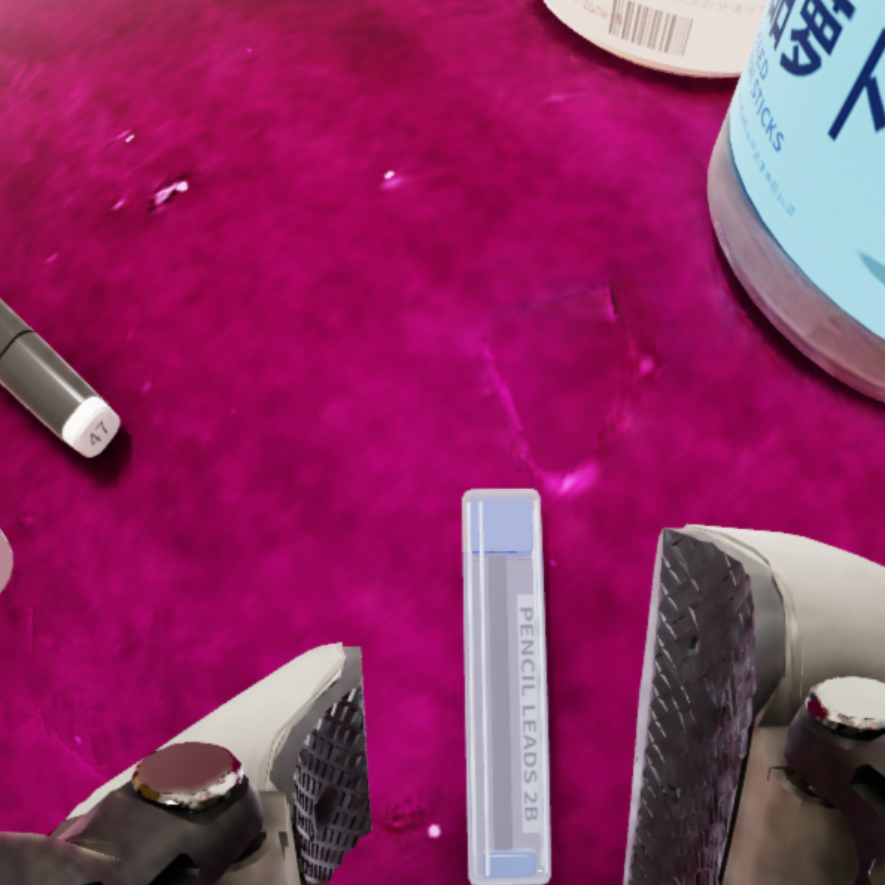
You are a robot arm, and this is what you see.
> how far is the pencil lead case at [498, 735] away from the gripper tips
(in m) Number only.
0.030
> Determine the axial distance between the fingertips and the spot at pixel [866, 349]. (in m) Number only.
0.045
> How much does the wrist need to advance for the fingertips to be even with the spot at pixel [793, 283], in m? Number only.
0.051
